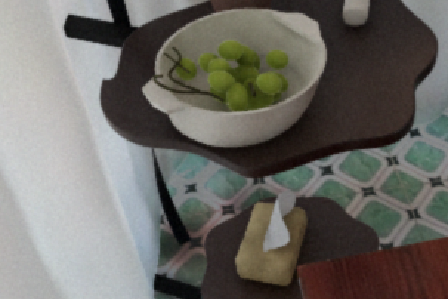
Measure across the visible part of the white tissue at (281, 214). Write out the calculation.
Real span ~ 8.9 cm
Edges: (277, 247), (285, 191)
Span in pixels = sqrt((285 - 277)**2 + (247 - 191)**2) = 57 px
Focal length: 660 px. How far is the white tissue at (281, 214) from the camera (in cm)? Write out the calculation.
Distance from the camera = focal length * real span / span in pixels = 660 * 8.9 / 57 = 103.1 cm
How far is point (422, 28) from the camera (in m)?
0.784
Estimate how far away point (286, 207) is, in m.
1.068
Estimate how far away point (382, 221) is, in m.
1.367
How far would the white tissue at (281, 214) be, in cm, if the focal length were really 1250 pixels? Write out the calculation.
Distance from the camera = focal length * real span / span in pixels = 1250 * 8.9 / 57 = 195.2 cm
